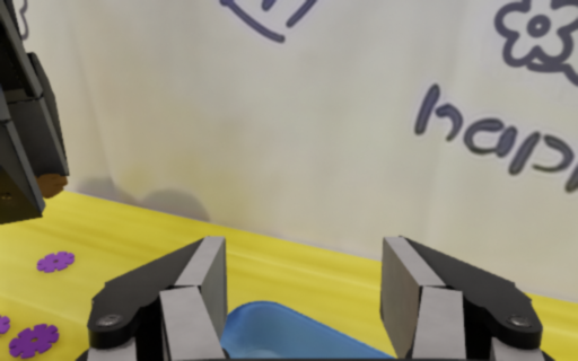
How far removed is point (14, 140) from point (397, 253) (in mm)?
140

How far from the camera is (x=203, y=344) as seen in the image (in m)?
0.070

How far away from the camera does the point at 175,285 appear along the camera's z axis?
0.305ft

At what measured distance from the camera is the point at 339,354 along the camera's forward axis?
0.272m

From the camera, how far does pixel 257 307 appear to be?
29.5 centimetres

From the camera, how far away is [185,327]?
75 millimetres

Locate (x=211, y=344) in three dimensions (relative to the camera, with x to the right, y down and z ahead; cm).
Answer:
(-1.3, 2.8, 7.0)

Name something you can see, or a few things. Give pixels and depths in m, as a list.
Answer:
- purple snowflake block (24, 346): 0.301 m

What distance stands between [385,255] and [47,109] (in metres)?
0.163

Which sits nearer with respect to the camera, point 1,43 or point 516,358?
point 516,358

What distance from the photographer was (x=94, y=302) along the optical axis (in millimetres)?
86

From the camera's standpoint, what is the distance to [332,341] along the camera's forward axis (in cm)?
27.3

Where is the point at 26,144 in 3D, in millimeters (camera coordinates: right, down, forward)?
(-118, -16, 187)

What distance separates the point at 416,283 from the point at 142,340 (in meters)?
0.062

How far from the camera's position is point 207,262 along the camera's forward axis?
107 millimetres

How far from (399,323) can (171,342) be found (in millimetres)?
64

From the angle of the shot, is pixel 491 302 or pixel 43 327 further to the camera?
pixel 43 327

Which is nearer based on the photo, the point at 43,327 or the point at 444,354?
the point at 444,354
